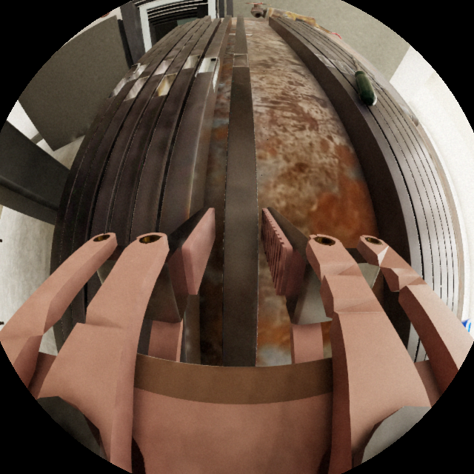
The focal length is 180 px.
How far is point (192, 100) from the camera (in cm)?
12.1
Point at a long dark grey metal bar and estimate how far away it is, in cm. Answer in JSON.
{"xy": [246, 258], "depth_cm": 9.1}
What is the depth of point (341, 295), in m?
0.023
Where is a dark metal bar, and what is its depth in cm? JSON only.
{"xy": [127, 87], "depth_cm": 13.7}
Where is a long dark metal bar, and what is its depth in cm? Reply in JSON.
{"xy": [121, 144], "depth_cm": 11.3}
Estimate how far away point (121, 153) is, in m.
0.111
